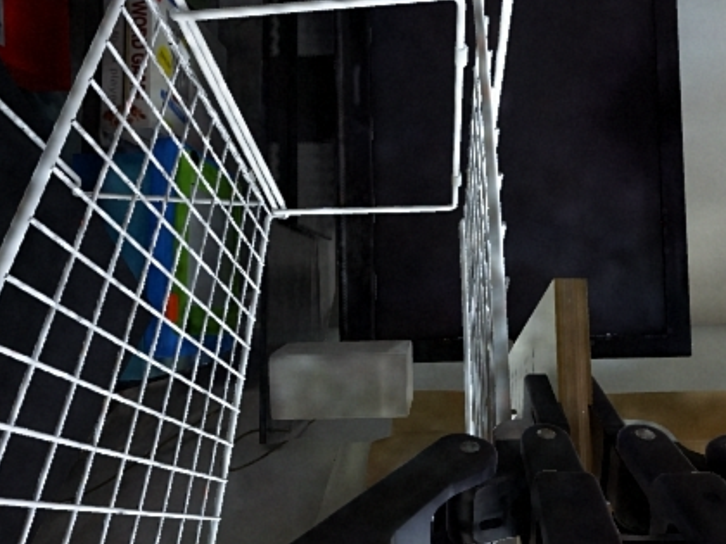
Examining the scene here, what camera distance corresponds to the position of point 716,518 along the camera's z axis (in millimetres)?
76

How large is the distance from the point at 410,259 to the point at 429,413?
0.891 ft

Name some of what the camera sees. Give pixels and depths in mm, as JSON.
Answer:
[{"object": "whitish-grey rectangular block", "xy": [382, 365], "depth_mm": 767}]

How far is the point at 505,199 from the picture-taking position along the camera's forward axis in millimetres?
907

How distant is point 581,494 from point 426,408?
2.709ft

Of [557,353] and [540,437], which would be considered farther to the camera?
[557,353]

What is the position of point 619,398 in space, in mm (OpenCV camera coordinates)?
(434, 213, 810)

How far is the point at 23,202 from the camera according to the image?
24.9 cm

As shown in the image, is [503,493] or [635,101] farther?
[635,101]

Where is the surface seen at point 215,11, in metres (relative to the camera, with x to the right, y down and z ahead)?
(-0.082, -0.153, 0.328)

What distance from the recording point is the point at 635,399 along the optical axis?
804 mm

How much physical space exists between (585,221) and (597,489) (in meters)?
0.874

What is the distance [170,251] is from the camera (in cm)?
80.0

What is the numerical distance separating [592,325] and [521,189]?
0.274m

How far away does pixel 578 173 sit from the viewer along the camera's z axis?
2.886 feet

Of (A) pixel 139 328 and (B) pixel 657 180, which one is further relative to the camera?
(B) pixel 657 180

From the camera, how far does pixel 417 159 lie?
94.5cm

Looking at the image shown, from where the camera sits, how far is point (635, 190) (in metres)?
0.856
